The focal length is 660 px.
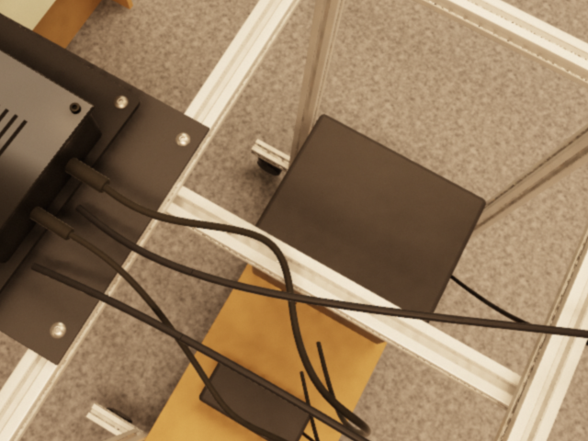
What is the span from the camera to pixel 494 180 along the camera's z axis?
3.598 ft

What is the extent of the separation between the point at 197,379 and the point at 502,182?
0.579 m

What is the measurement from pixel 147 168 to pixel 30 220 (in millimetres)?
74

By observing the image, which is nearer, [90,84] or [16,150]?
[16,150]

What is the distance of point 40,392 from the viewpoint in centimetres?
36.9

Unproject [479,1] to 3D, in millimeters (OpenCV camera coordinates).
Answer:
(133, -157, 469)

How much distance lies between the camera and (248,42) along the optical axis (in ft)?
1.413

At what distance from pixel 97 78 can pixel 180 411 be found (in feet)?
2.005

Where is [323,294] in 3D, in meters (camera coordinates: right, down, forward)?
(0.018, 0.045, 0.410)

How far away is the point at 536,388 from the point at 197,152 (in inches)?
9.49

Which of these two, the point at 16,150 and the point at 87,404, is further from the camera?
the point at 87,404

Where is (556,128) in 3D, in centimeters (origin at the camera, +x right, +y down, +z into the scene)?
(44.5, -15.7, 112.5)

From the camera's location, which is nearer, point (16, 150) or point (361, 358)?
point (16, 150)

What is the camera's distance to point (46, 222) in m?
0.352

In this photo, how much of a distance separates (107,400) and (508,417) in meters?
0.725

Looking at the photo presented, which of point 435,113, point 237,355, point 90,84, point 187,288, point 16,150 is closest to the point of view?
point 16,150

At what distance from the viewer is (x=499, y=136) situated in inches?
43.92

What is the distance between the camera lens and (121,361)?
0.995 m

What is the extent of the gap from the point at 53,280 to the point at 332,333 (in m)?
0.601

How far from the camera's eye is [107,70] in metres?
1.102

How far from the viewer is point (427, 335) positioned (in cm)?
40.8

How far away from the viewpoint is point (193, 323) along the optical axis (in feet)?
3.328

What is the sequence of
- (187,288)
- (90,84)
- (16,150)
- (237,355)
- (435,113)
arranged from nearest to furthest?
(16,150)
(90,84)
(237,355)
(187,288)
(435,113)
